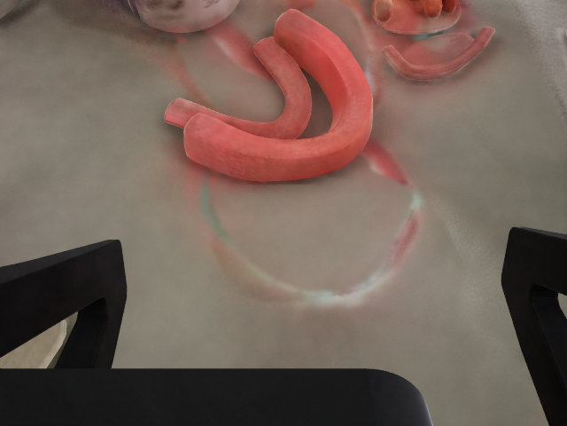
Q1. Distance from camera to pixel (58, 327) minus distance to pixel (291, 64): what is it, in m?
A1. -0.041 m

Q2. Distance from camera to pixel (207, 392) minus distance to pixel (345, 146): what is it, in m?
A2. -0.151 m

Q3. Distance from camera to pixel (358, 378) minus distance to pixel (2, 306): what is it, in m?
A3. -0.029 m

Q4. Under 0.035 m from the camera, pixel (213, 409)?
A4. No

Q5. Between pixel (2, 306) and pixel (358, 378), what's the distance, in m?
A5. 0.052 m

